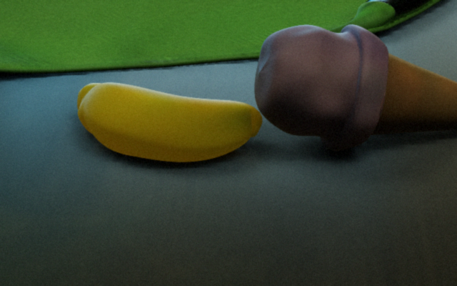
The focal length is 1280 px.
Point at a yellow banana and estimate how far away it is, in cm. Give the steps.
Pixel: (133, 126)
Edges: (77, 112), (249, 138)
Span in pixels = √((249 − 77)² + (138 − 112)²) = 174 px
Actual span ≈ 5.9 cm
Depth = focal length × actual span / span in pixels = 1280 × 5.9 / 174 = 43.4 cm
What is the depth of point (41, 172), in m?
0.41
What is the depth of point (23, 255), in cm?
36.7
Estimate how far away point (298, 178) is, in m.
0.40
